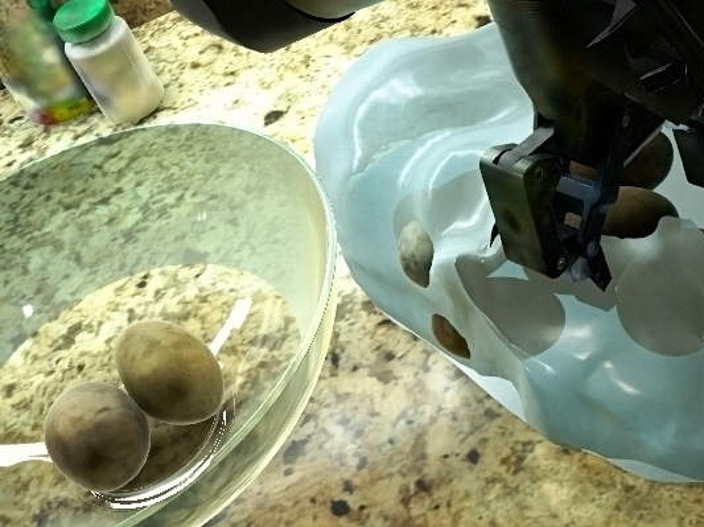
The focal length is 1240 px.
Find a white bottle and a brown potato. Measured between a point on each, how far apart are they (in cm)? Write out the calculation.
White bottle: pixel (128, 93), depth ≈ 89.1 cm
Brown potato: pixel (110, 449), depth ≈ 62.2 cm
Gap in the image plane ≈ 22.3 cm
Depth gap = 89.1 - 62.2 = 26.9 cm
Distance = sqrt(gap in the image plane^2 + depth gap^2) = sqrt(22.3^2 + 26.9^2) = 34.9 cm
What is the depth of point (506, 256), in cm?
54.9
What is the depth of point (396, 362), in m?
0.669
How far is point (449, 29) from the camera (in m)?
0.869
